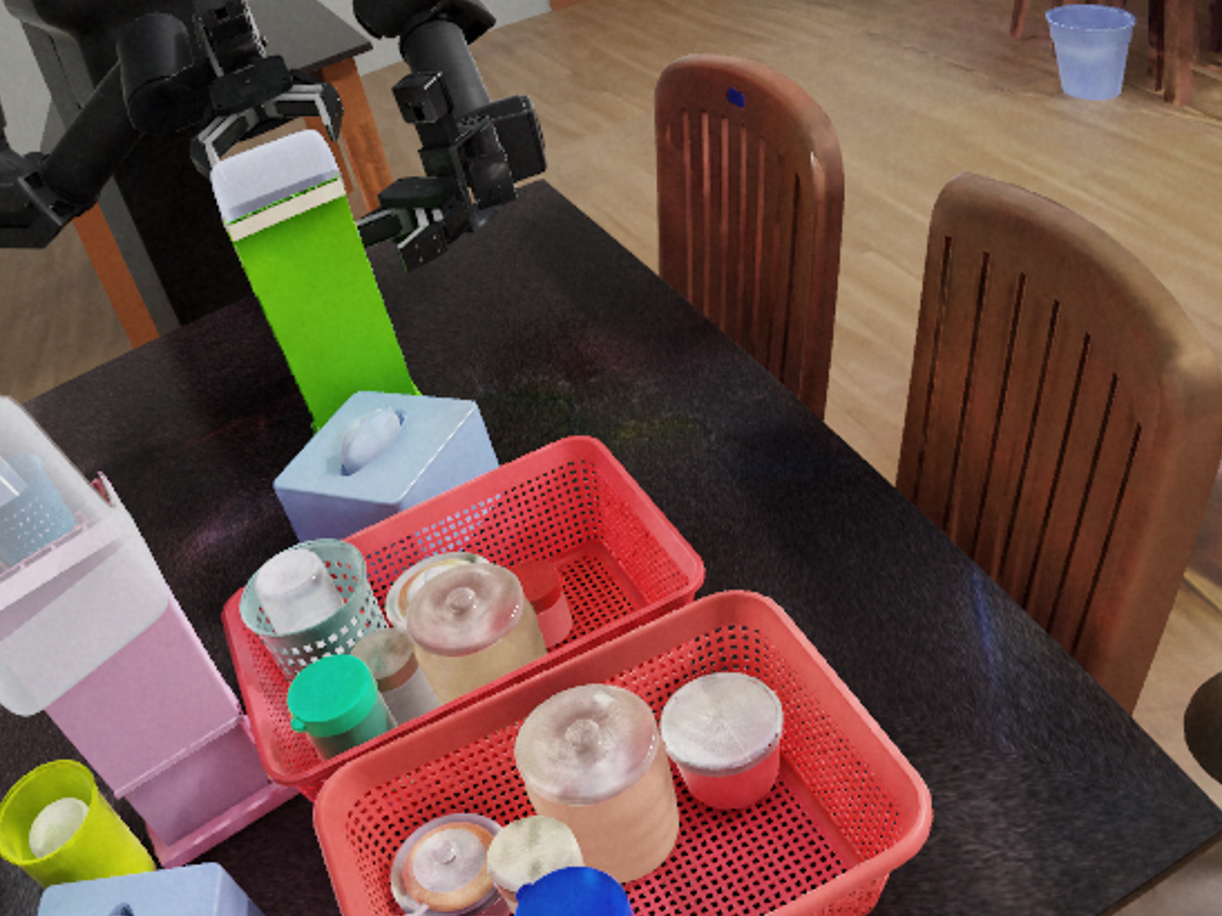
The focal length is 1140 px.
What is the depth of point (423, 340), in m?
1.203
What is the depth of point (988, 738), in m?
0.702
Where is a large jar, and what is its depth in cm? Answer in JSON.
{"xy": [581, 756], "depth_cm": 62.2}
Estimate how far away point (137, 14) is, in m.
1.132
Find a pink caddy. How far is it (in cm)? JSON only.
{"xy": [16, 517], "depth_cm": 42.8}
